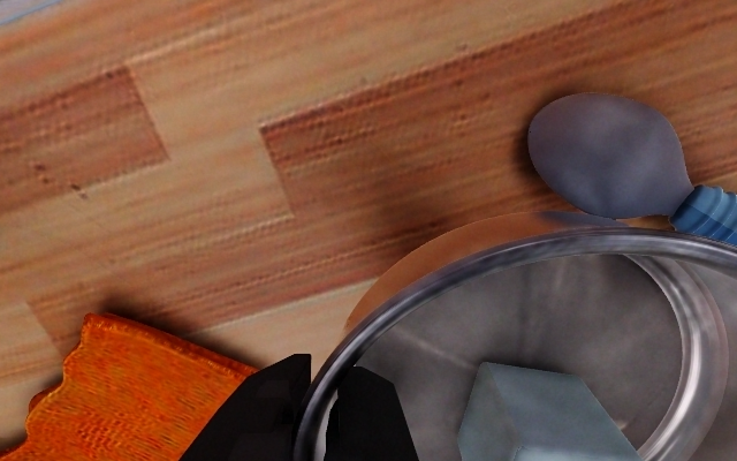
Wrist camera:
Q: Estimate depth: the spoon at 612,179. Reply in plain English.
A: 114 millimeters, roughly.
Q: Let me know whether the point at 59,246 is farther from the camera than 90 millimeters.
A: Yes.
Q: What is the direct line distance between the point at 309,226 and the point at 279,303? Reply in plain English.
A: approx 32 millimeters
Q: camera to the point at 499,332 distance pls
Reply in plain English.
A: Depth: 91 millimeters.
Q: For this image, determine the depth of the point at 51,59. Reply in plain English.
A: Depth: 119 millimeters.
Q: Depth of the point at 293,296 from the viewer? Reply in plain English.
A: The depth is 143 millimeters.
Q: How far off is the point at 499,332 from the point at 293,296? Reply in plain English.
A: Roughly 78 millimeters in a straight line.
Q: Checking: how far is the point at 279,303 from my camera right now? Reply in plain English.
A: Close to 144 millimeters.
